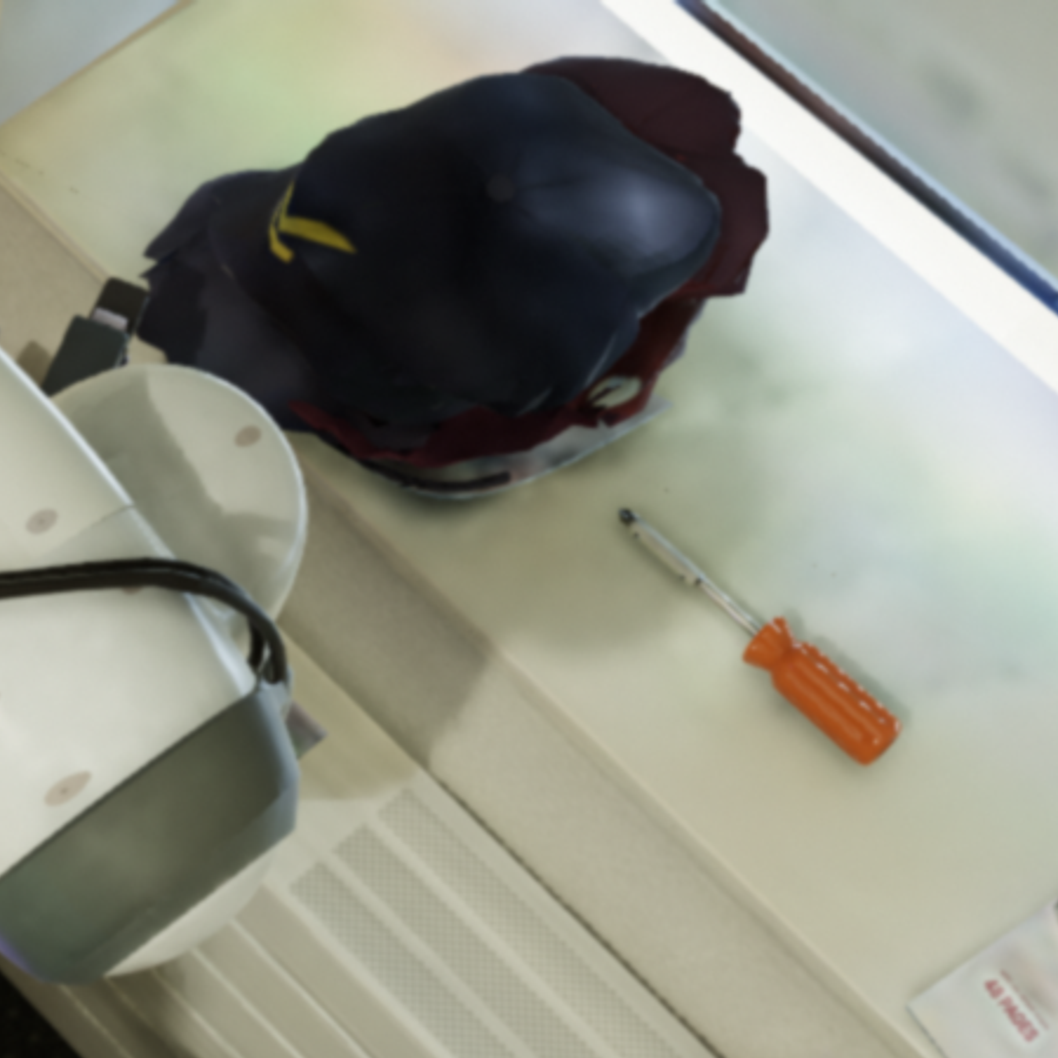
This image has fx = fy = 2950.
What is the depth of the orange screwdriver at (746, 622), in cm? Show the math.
True size: about 18.4 cm
Edge pixels: (621, 510), (887, 749)
Size in pixels = sqrt((887 - 621)^2 + (749 - 510)^2) = 358 px
Distance = focal length * true size / size in pixels = 2950 * 18.4 / 358 = 151.6 cm
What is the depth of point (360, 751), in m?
1.634
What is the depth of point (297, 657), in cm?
165.6
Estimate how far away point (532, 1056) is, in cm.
156.2
